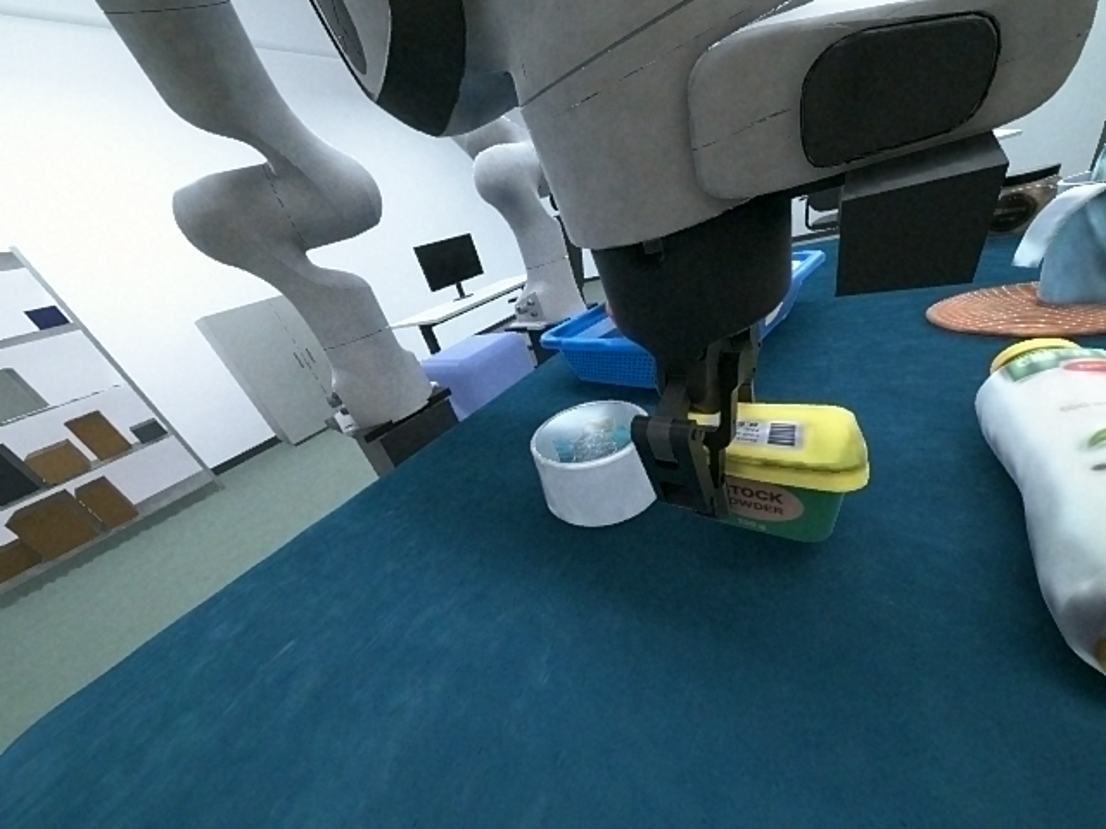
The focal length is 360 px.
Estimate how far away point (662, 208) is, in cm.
10.6
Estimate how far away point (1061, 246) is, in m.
0.341
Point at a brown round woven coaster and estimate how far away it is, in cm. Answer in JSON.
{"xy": [1013, 311], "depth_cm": 37.1}
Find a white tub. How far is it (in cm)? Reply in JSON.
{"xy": [607, 482], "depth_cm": 26.1}
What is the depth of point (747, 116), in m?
0.087
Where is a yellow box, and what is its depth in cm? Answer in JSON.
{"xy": [795, 489], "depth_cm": 18.2}
